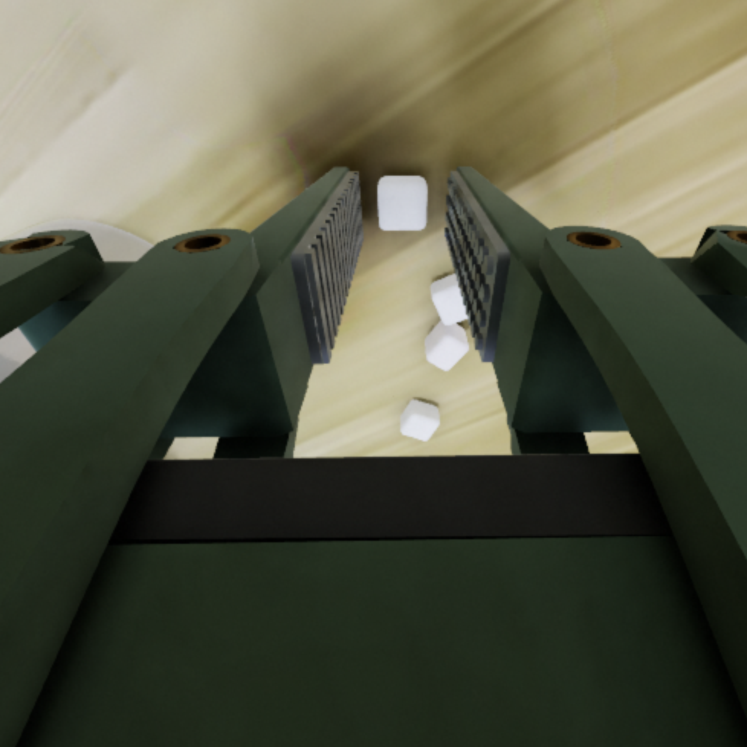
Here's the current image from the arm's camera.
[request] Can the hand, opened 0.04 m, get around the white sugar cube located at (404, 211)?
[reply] yep
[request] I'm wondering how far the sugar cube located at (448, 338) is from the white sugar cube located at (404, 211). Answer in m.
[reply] roughly 0.052 m
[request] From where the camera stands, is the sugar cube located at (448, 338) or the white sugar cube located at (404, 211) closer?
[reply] The white sugar cube, it seems.
